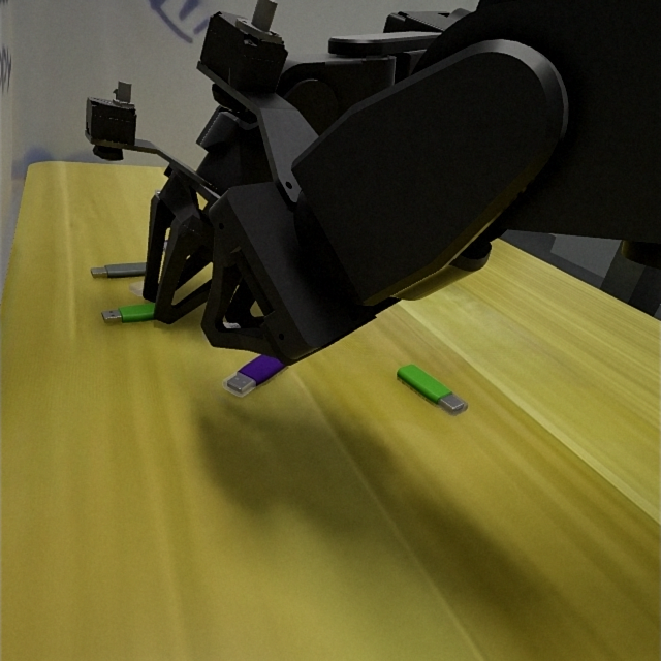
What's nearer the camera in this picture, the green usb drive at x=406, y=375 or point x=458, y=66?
Point x=458, y=66, by the look of it.
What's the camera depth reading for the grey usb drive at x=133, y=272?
The depth is 43.0 centimetres.
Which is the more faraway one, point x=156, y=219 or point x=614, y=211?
Farther: point x=156, y=219
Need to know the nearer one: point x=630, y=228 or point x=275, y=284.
Point x=630, y=228 is closest.
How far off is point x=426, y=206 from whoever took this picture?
The camera is 14.5 centimetres from point x=426, y=206.
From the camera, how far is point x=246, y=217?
17.5 centimetres or so.
